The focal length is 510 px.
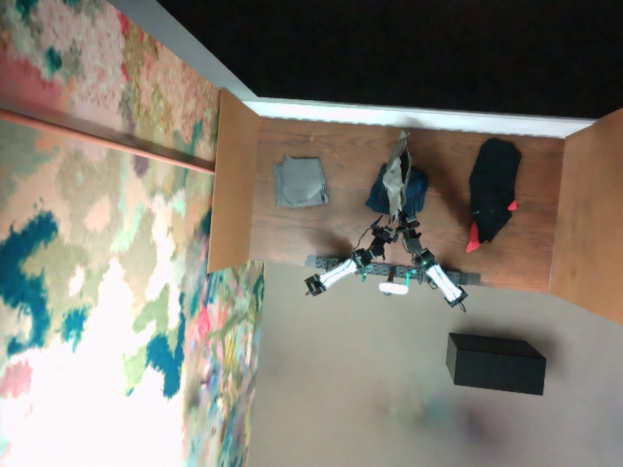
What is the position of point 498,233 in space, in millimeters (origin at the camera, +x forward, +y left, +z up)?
(2646, -975, -3)

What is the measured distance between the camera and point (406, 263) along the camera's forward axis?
2720 mm

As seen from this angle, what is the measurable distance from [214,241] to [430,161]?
3.974 feet

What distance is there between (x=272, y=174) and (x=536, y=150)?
139.3 centimetres

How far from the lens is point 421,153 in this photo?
8.837 feet

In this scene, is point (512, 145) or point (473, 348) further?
point (473, 348)

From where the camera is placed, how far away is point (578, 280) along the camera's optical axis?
225.3cm

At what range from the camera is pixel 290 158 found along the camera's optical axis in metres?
2.787

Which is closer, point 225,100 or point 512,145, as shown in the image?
point 225,100

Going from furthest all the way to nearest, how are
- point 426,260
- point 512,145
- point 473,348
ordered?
1. point 473,348
2. point 512,145
3. point 426,260

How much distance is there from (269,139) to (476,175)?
3.692ft

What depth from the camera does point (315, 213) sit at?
278.6cm

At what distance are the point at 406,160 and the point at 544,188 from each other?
78.7cm

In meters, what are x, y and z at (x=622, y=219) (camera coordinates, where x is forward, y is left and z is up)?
(1.896, -1.160, 0.053)

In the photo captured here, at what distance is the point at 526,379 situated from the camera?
9.619 feet

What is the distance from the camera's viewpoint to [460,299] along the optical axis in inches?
89.66

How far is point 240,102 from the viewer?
2473mm
